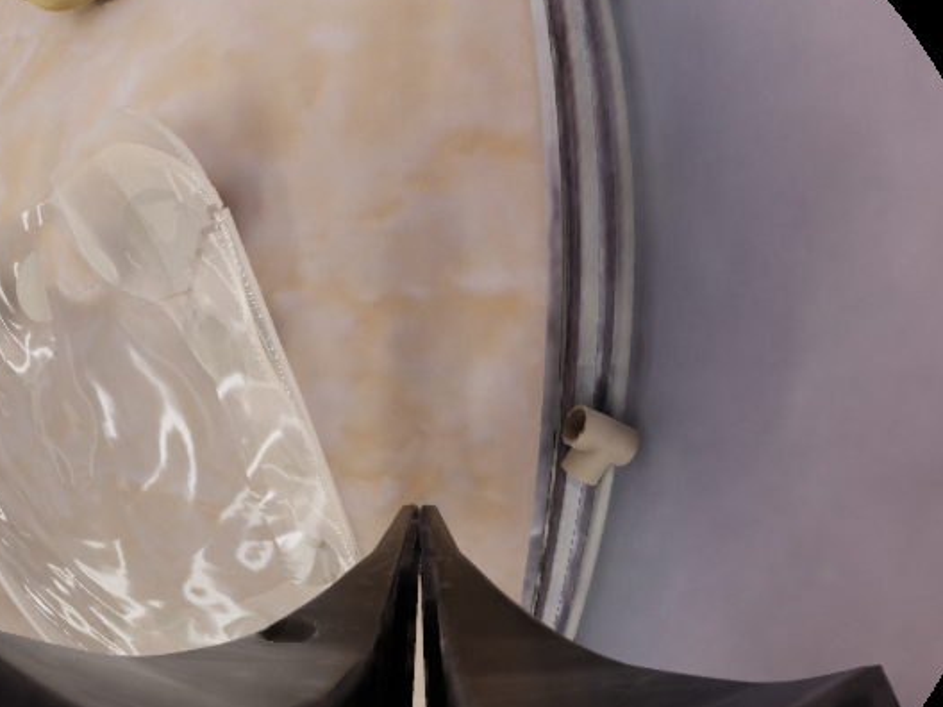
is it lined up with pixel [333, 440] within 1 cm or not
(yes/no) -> No.
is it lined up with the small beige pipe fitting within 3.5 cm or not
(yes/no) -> No.
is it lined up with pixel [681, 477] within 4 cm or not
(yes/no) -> No.
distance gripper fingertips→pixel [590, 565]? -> 16 cm.
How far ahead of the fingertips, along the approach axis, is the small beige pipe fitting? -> 4 cm.
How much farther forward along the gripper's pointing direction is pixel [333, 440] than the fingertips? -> 2 cm.
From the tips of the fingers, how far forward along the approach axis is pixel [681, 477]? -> 2 cm.
